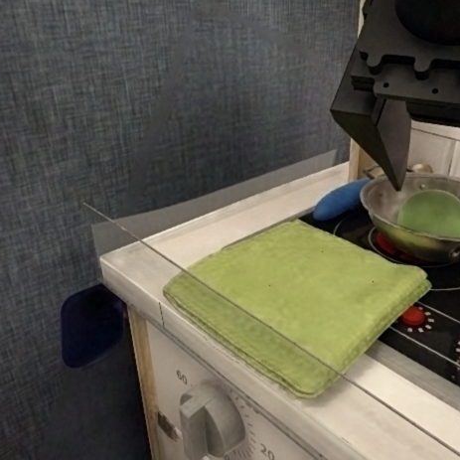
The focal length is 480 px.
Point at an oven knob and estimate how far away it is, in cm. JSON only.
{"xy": [205, 411], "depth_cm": 24.6}
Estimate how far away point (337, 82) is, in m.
0.534
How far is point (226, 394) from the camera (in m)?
0.251
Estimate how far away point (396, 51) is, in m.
0.193
